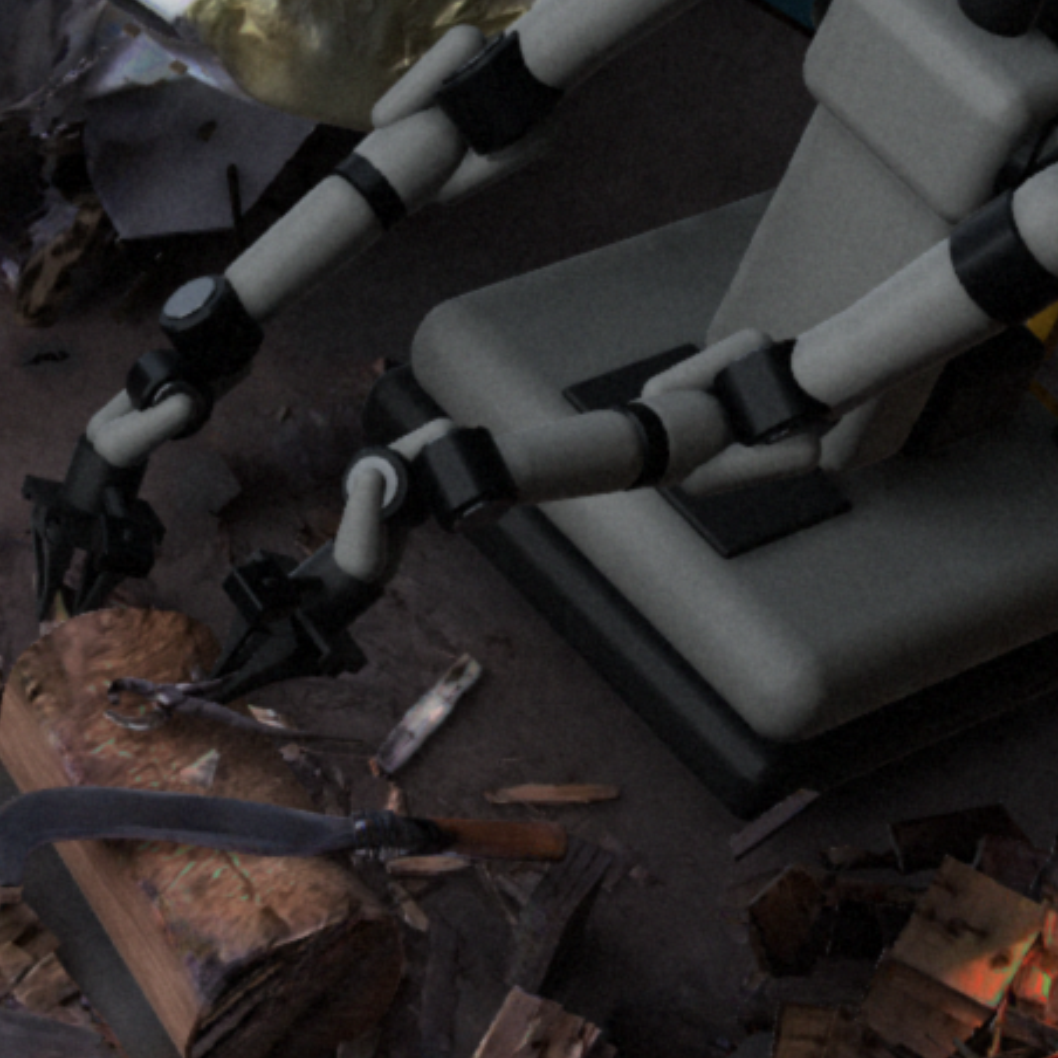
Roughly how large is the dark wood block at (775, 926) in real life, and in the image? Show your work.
Real span ≈ 7.2 cm
Edges: (752, 950), (817, 885)
Span in pixels = sqrt((817 - 752)^2 + (950 - 885)^2) = 92 px
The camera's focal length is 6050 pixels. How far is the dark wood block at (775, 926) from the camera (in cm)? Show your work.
Depth = focal length * real span / span in pixels = 6050 * 7.2 / 92 = 473.5 cm
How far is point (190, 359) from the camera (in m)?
4.567
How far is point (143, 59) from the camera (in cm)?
473.0
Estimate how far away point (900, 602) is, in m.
4.686
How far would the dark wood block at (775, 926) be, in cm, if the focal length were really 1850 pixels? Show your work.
Depth = focal length * real span / span in pixels = 1850 * 7.2 / 92 = 144.8 cm
